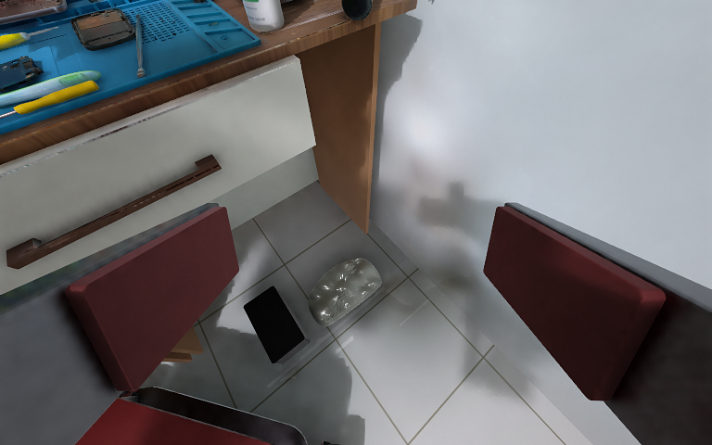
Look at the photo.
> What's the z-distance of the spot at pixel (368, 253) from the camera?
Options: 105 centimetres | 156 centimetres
105 centimetres
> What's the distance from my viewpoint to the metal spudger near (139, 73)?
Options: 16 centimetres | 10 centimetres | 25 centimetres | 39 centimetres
25 centimetres
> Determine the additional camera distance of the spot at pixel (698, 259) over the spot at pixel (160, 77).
6 centimetres
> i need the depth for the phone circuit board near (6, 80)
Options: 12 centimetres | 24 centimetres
24 centimetres
